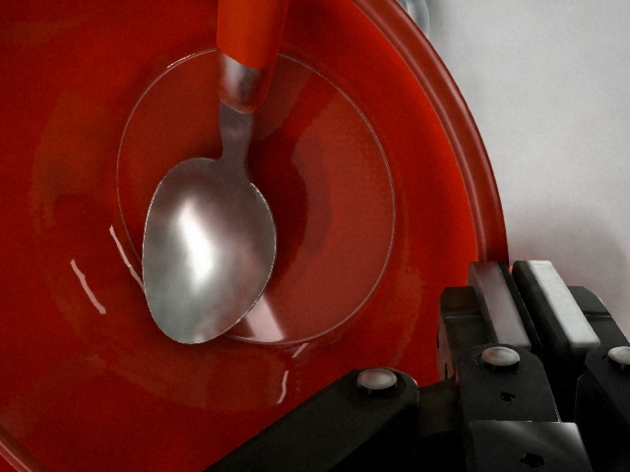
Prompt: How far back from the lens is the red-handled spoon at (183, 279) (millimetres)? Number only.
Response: 253

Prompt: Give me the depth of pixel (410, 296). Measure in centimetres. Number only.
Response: 22.2

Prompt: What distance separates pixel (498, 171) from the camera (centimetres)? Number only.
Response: 33.0

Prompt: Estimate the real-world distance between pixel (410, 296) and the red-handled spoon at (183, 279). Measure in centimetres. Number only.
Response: 7.1

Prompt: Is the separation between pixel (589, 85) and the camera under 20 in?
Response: yep

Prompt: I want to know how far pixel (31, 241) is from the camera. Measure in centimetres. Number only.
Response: 24.9

